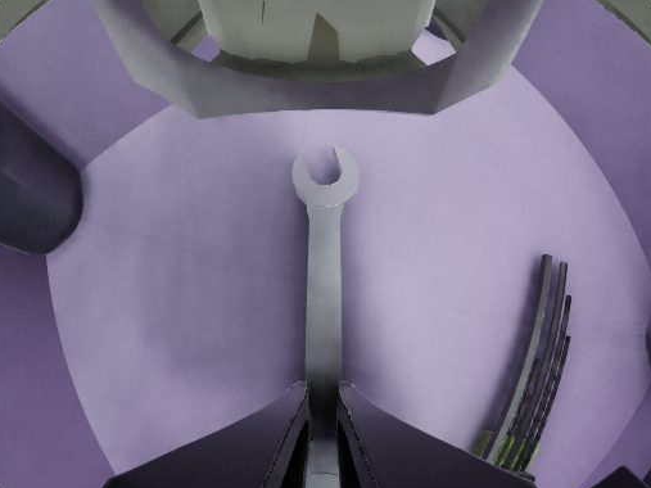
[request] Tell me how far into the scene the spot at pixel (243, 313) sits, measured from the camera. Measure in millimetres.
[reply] 114mm
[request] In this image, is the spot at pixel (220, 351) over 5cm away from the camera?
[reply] Yes
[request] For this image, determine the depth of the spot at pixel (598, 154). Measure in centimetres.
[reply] 13.0cm
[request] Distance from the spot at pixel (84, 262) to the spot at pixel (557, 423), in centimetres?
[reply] 28.0cm
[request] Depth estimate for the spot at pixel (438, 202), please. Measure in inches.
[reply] 5.0in
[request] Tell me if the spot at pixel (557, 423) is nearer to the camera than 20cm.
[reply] Yes
